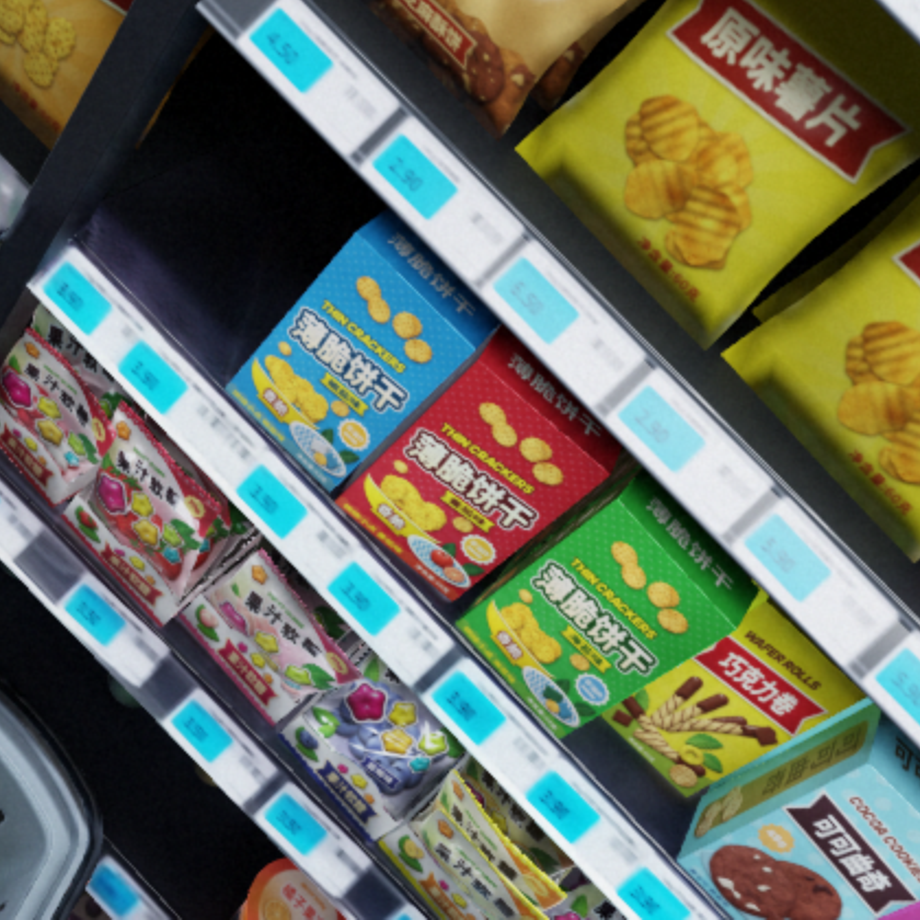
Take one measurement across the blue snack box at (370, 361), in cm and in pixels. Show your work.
Real span ≈ 8.9 cm
Edges: (302, 293), (415, 407)
Apparent span = √((415 − 302)² + (407 − 293)²) = 161 px
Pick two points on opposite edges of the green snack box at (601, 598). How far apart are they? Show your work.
Real span ≈ 9.6 cm
Edges: (552, 536), (661, 675)
Apparent span = √((661 − 552)² + (675 − 536)²) = 177 px
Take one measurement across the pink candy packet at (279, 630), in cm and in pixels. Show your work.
Real span ≈ 10.0 cm
Edges: (235, 574), (326, 689)
Apparent span = √((326 − 235)² + (689 − 574)²) = 147 px
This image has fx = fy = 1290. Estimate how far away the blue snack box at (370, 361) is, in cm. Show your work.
Depth = focal length × real span / apparent span = 1290 × 8.9 / 161 = 71.3 cm
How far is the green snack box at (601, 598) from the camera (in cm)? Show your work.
Depth = focal length × real span / apparent span = 1290 × 9.6 / 177 = 70.0 cm
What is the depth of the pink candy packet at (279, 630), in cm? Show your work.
Depth = focal length × real span / apparent span = 1290 × 10.0 / 147 = 87.8 cm
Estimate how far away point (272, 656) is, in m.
0.88
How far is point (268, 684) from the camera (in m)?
0.90
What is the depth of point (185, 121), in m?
0.90
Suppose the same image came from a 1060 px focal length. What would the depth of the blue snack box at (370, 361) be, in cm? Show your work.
Depth = focal length × real span / apparent span = 1060 × 8.9 / 161 = 58.6 cm
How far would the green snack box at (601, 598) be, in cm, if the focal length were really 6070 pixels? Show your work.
Depth = focal length × real span / apparent span = 6070 × 9.6 / 177 = 329.2 cm
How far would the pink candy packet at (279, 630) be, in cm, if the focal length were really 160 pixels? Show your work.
Depth = focal length × real span / apparent span = 160 × 10.0 / 147 = 10.9 cm
